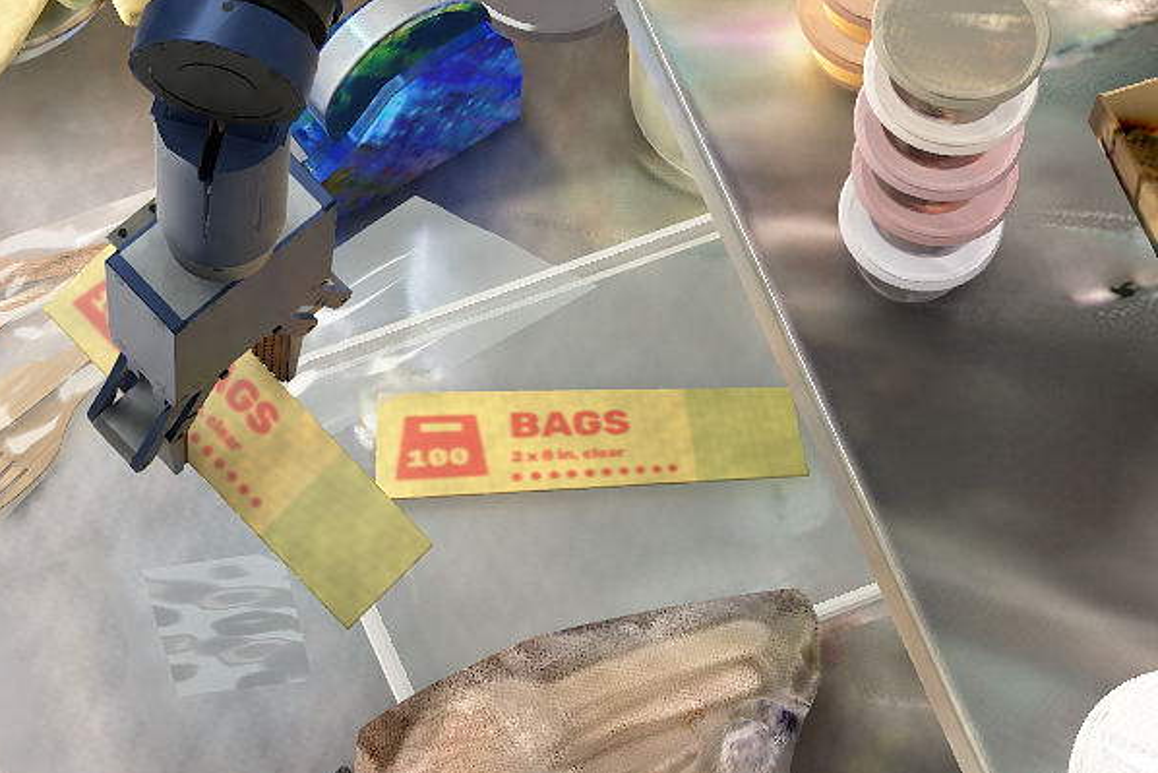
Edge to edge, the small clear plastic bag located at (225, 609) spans 0.06 m.
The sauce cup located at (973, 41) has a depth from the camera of 1.30 m.
